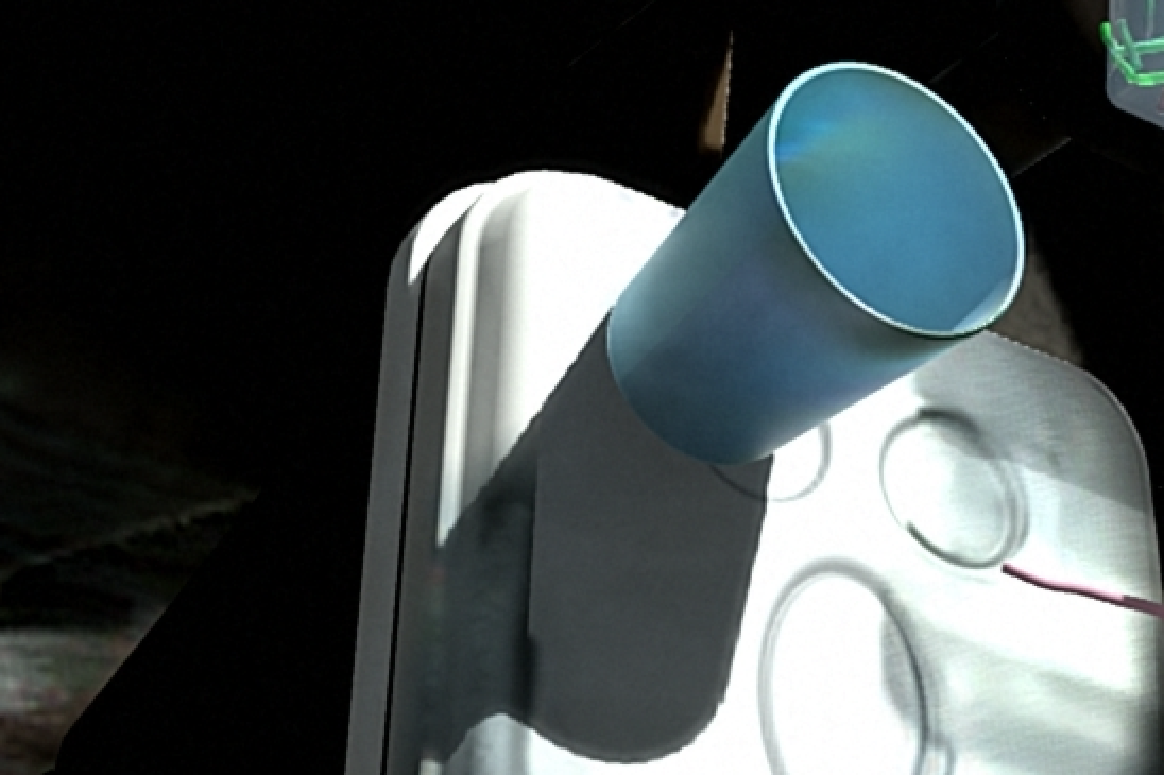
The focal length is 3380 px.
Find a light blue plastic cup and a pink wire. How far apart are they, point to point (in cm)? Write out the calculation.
Light blue plastic cup: at (888, 236), depth ~ 83.7 cm
Pink wire: at (1029, 576), depth ~ 72.1 cm
Gap in the image plane ~ 9.2 cm
Depth gap = 83.7 - 72.1 = 11.6 cm
Straight-line distance = sqrt(gap in the image plane**2 + depth gap**2) = sqrt(9.2**2 + 11.6**2) = 14.8 cm
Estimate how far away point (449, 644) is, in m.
0.796
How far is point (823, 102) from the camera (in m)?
0.807
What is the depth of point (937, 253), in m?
0.828
